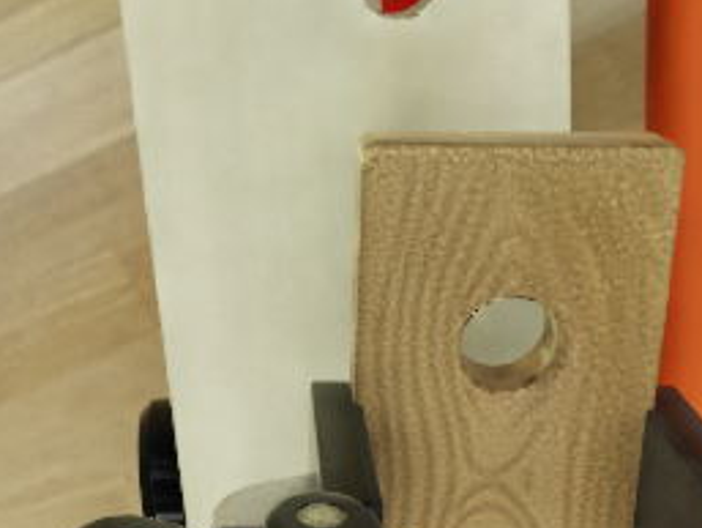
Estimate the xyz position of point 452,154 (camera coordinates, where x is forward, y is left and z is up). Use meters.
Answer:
(0.144, -0.012, 0.013)

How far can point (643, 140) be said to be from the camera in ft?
0.488

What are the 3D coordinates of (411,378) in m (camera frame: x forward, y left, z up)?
(0.153, -0.008, -0.015)

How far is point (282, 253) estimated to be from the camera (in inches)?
7.56

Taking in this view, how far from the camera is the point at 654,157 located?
0.480 ft

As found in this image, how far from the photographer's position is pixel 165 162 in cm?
18.6

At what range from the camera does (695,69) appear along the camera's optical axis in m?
0.242

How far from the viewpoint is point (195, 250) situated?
191 mm

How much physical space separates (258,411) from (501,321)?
0.045m

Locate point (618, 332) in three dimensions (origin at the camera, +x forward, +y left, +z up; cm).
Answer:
(15.3, -3.5, -0.9)

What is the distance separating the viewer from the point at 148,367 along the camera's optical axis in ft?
1.064

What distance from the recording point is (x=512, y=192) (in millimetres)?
146

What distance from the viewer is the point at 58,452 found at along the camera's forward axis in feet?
1.081
